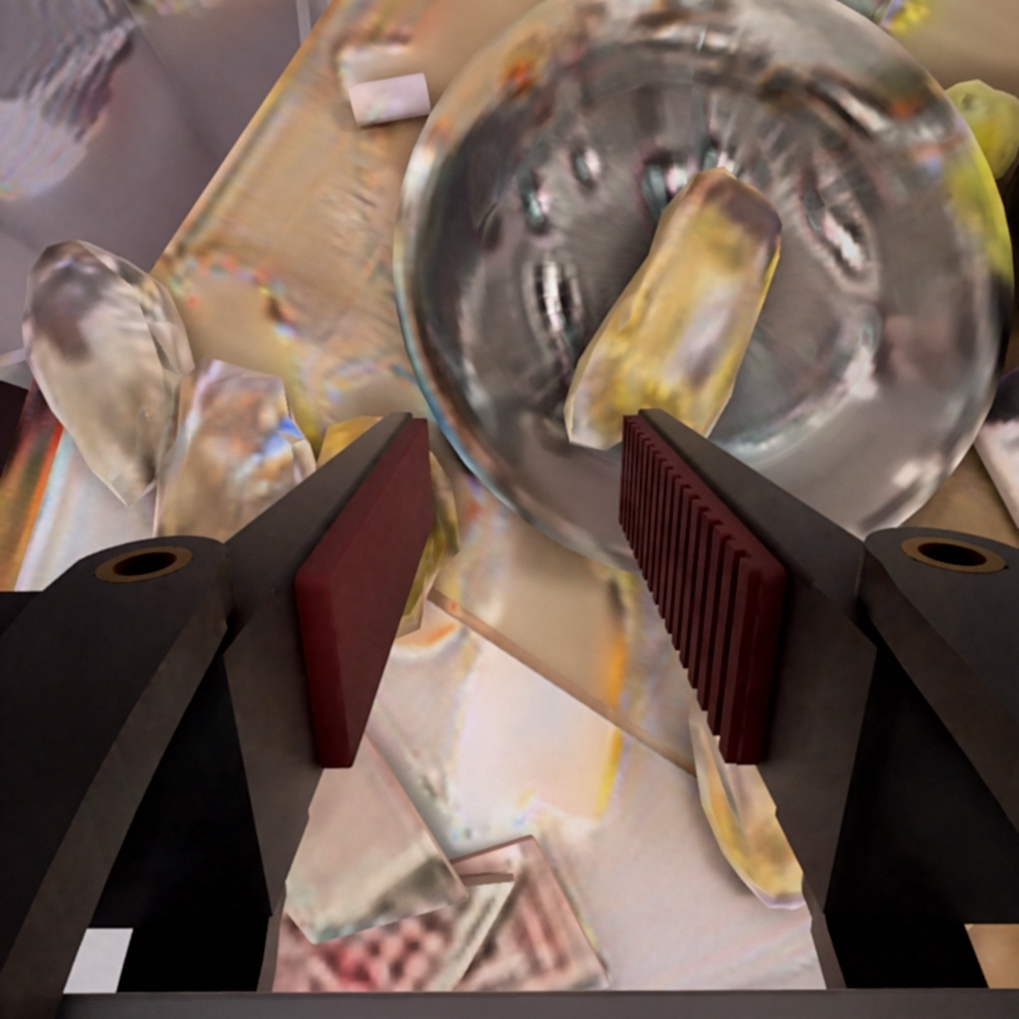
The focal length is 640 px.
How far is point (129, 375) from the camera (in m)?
0.148
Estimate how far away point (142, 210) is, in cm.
36.4
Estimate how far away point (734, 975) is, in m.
0.152
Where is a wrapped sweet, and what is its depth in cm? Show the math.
Position in the image: (694, 305)
Edges: (623, 291), (742, 358)
Apparent span = sqrt((742 - 623)**2 + (358 - 291)**2) = 137 px
Physical span ~ 3.3 cm
Depth = focal length * physical span / apparent span = 640 * 3.3 / 137 = 15.4 cm
